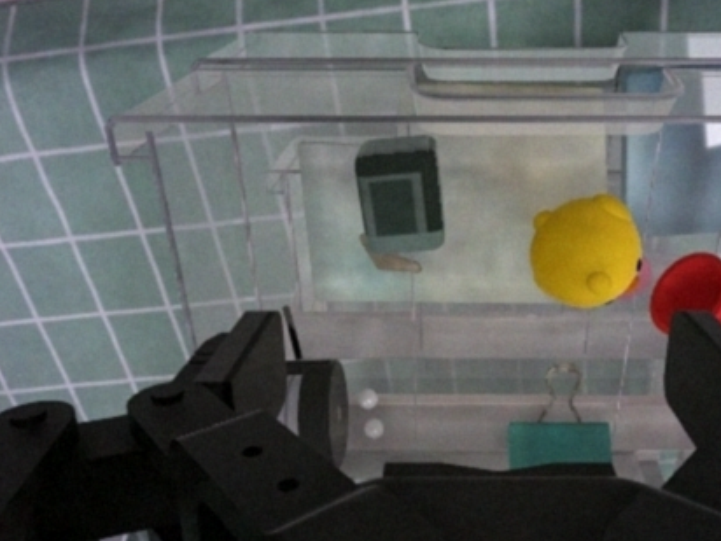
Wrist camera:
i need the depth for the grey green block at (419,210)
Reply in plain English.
Depth: 7.8 inches.
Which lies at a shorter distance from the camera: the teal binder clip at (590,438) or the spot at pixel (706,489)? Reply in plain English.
Pretty sure it's the spot at pixel (706,489).
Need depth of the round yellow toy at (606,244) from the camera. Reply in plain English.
Close to 7.5 inches.
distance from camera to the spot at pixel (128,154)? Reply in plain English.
7.0 inches from the camera.
